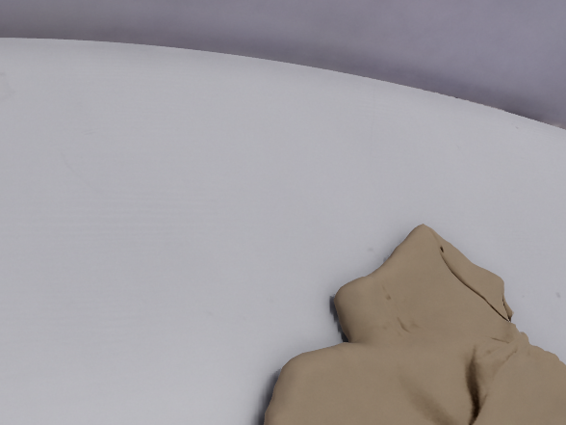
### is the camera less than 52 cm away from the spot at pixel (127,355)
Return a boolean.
True

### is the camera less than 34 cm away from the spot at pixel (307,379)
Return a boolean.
True

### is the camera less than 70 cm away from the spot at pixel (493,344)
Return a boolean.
True

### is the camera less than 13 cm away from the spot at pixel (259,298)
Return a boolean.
False

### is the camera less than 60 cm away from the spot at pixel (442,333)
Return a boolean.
True

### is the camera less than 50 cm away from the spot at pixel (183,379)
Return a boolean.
True

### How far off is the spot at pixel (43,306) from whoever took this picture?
22.8 cm

